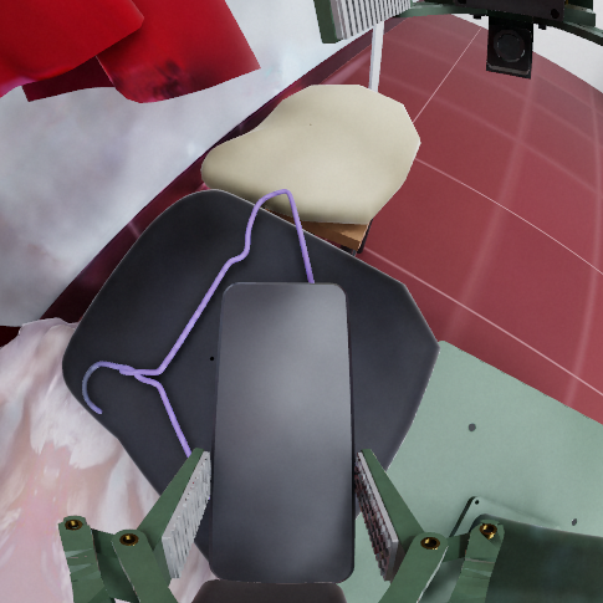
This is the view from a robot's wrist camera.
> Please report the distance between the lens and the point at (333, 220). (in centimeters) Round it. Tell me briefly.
About 47 centimetres from the camera.
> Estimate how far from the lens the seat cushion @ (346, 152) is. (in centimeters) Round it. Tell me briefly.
45 centimetres, roughly.
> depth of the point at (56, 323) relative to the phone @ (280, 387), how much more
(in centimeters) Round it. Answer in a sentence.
The point at (56, 323) is 21 centimetres farther back.
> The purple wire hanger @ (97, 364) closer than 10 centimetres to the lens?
no
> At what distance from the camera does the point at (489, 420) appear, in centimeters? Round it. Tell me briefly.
44 centimetres.
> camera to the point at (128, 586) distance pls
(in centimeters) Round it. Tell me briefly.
8 centimetres.
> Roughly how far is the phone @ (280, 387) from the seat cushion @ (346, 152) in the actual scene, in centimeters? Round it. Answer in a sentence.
It comes to 37 centimetres.
